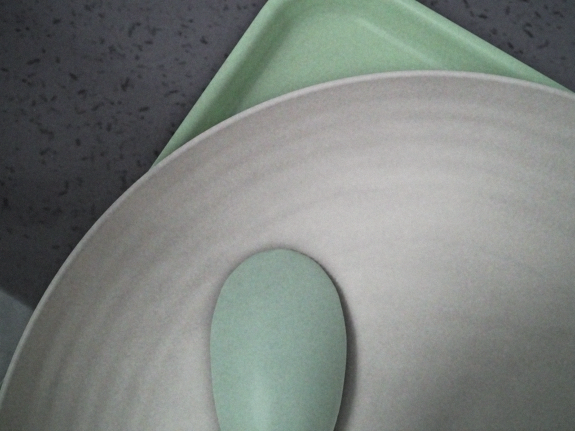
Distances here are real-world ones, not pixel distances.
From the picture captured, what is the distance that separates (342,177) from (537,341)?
7.2 centimetres

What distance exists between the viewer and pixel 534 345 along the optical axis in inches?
7.34

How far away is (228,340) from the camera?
173 millimetres

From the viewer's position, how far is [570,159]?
18.4 cm

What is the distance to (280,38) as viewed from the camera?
207mm

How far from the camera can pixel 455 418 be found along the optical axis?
0.183 m

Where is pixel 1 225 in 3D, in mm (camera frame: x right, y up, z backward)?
(-88, -3, -202)

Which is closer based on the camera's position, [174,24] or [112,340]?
[112,340]

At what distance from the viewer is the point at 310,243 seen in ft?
0.631

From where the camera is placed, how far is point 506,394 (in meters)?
0.184

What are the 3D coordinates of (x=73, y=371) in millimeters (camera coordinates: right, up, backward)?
(-57, -42, -176)

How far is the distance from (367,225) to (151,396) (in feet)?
0.258

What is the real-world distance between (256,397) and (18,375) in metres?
0.059

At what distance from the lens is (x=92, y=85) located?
0.210 m

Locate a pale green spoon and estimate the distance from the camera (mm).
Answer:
(285, 389), 164 mm

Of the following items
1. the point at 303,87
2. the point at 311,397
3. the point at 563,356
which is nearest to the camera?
the point at 311,397

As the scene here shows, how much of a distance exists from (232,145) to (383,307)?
0.207 feet

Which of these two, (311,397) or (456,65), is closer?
(311,397)
